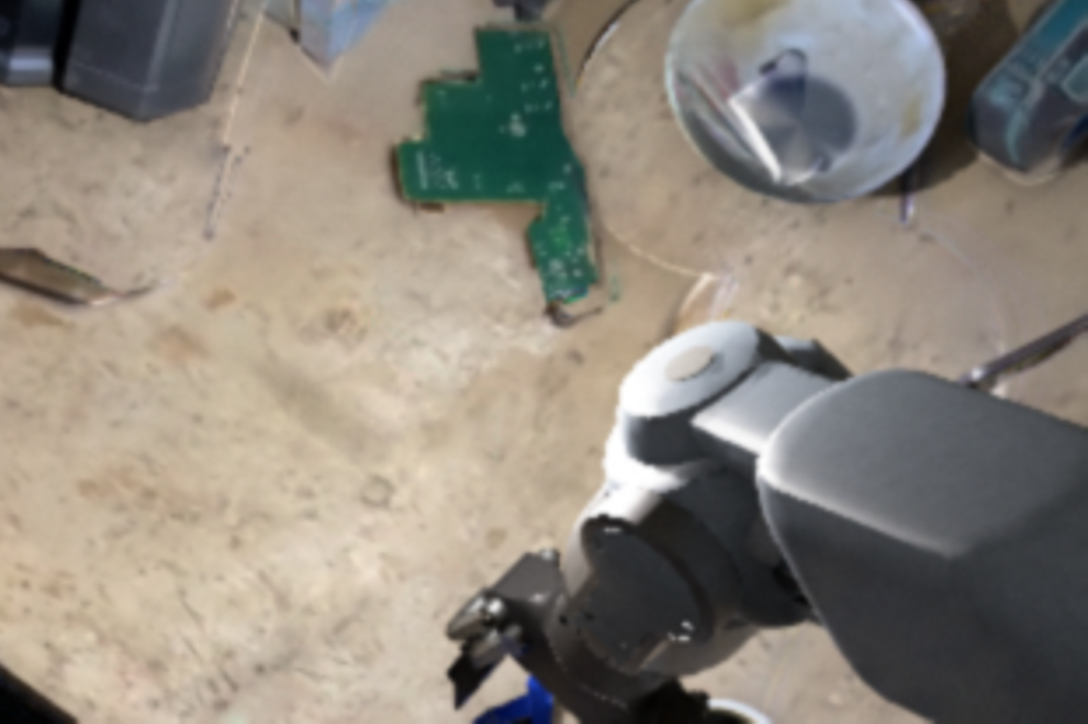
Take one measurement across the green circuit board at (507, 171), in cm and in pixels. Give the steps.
True size ~ 7.8 cm
Edges: (405, 197), (577, 154)
Size in pixels = sqrt((577 - 405)**2 + (197 - 154)**2) = 177 px
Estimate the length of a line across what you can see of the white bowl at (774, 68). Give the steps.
True size ~ 11.6 cm
Edges: (665, 80), (947, 80)
Size in pixels = 947 - 665 = 282 px
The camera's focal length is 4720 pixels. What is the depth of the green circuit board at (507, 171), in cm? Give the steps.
Distance = focal length * true size / size in pixels = 4720 * 7.8 / 177 = 208.0 cm
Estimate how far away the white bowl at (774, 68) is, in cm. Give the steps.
Distance = focal length * true size / size in pixels = 4720 * 11.6 / 282 = 194.2 cm
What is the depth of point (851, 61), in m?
2.001
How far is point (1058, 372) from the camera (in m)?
1.939
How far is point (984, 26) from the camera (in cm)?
201.7
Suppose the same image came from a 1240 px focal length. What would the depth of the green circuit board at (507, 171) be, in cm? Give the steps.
Distance = focal length * true size / size in pixels = 1240 * 7.8 / 177 = 54.6 cm
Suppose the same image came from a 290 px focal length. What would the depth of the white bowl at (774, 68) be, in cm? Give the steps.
Distance = focal length * true size / size in pixels = 290 * 11.6 / 282 = 11.9 cm
